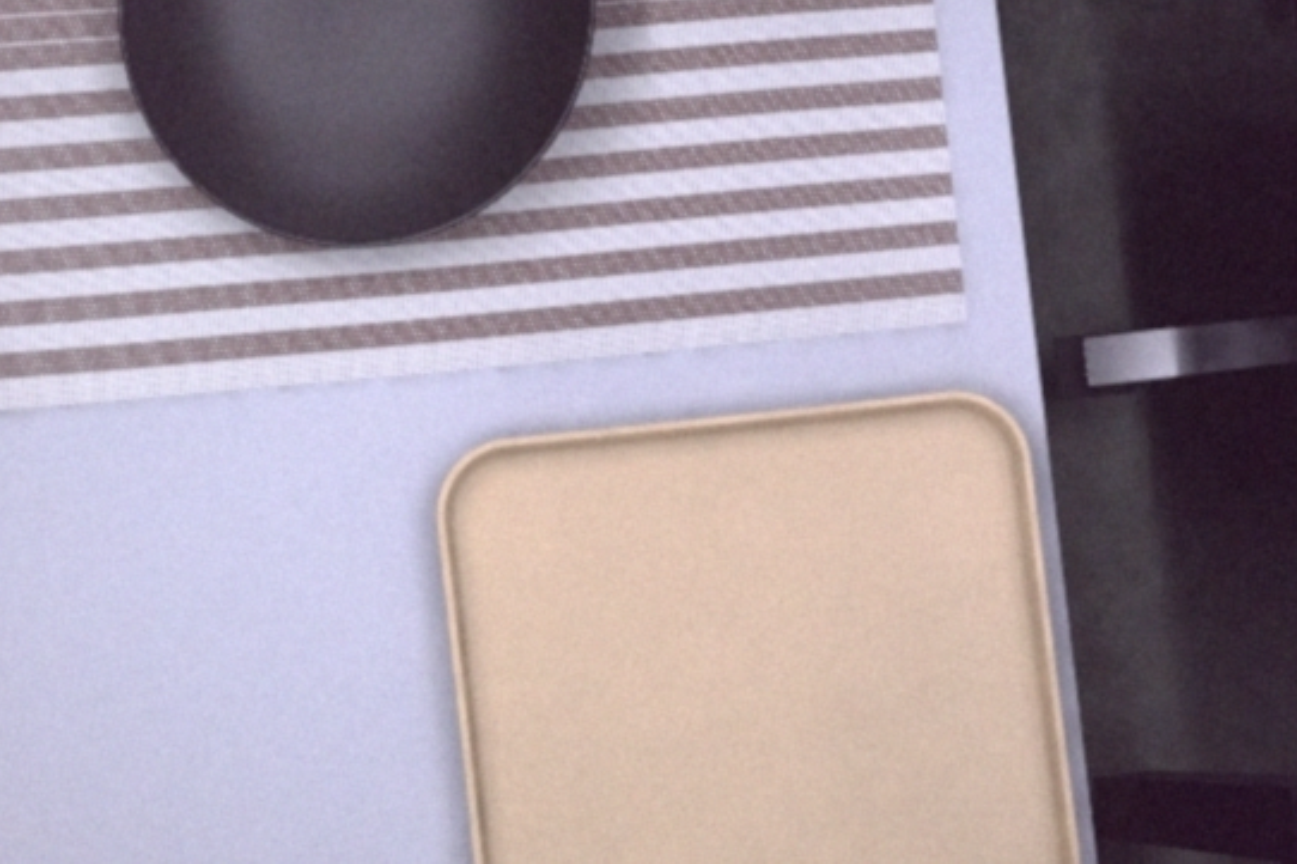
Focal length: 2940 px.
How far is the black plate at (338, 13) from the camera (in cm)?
128.7
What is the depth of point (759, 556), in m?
1.301
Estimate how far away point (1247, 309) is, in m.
2.085
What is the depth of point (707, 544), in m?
1.298
